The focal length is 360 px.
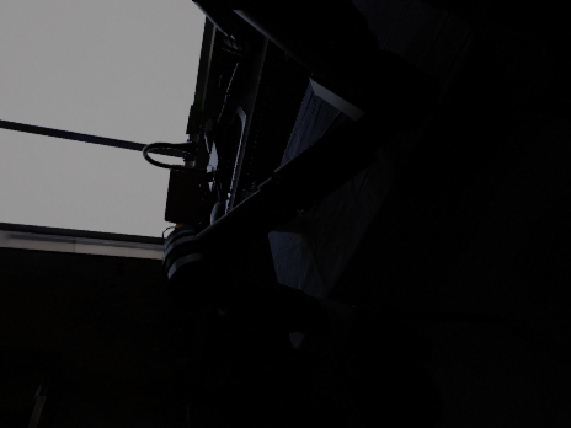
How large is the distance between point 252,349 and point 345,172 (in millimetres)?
2045

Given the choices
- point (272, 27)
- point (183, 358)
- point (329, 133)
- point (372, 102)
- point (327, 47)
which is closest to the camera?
point (272, 27)

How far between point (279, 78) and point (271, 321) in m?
1.280

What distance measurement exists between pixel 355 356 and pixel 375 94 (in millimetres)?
305

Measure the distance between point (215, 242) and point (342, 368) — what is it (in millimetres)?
2039

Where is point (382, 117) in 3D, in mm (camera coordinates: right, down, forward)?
(103, -103, 386)

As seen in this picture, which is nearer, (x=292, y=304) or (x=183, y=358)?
(x=292, y=304)

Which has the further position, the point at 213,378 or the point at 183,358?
the point at 183,358

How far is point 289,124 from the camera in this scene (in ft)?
5.133

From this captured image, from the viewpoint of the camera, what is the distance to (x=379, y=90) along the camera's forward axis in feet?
1.322

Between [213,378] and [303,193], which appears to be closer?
[303,193]

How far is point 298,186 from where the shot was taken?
367mm

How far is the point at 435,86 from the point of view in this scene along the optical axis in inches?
15.76

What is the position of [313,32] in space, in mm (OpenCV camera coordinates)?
(24, -161, 319)

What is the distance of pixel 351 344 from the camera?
34.7 cm

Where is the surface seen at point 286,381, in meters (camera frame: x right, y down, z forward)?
(0.002, 1.142, 2.434)

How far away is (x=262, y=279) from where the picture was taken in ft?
1.222

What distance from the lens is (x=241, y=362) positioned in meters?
2.238

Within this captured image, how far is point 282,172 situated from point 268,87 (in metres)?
1.194

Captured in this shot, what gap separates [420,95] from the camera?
39.6cm

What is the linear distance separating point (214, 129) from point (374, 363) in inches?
56.28

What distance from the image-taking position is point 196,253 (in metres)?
0.346

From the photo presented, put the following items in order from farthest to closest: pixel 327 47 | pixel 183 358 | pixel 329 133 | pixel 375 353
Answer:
pixel 183 358 → pixel 329 133 → pixel 375 353 → pixel 327 47
